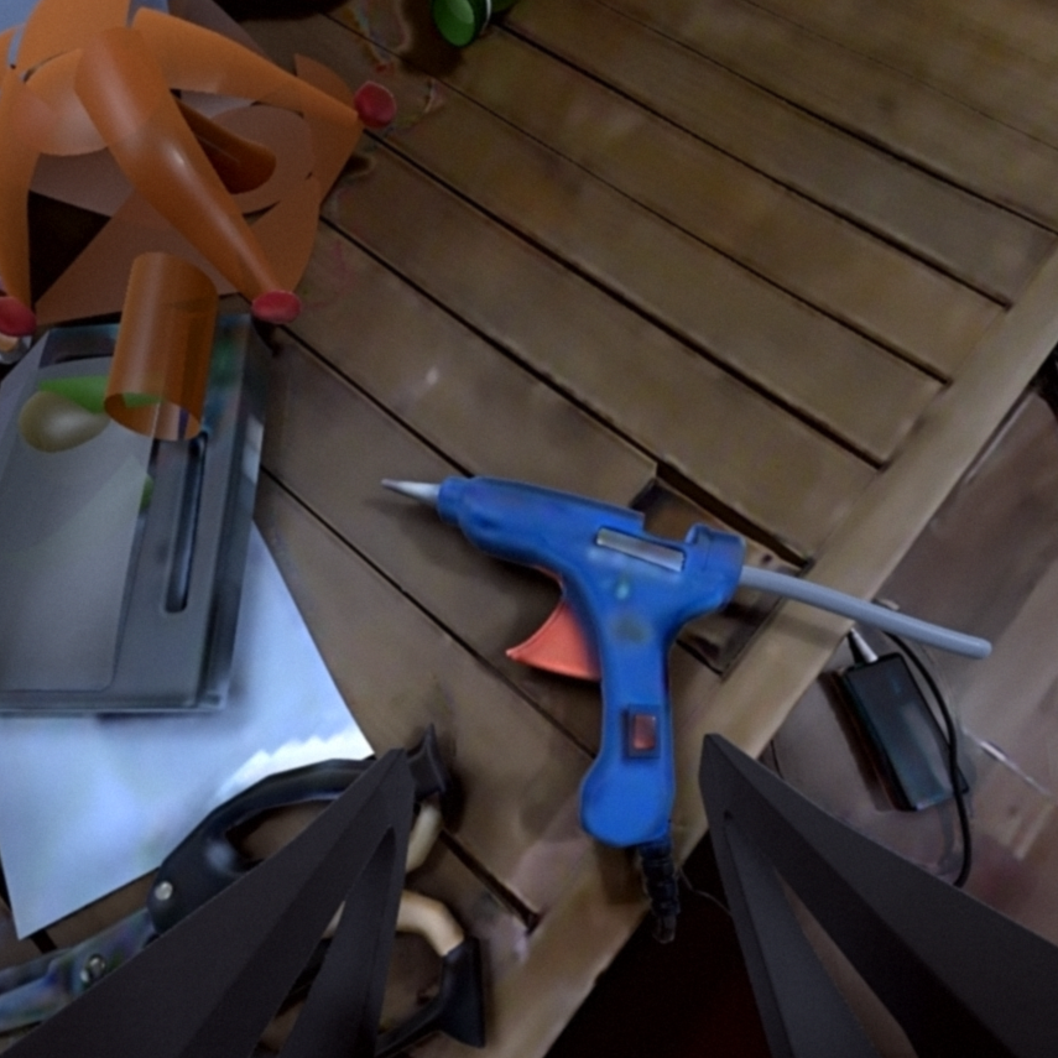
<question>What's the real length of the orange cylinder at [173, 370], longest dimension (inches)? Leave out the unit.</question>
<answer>2.5</answer>
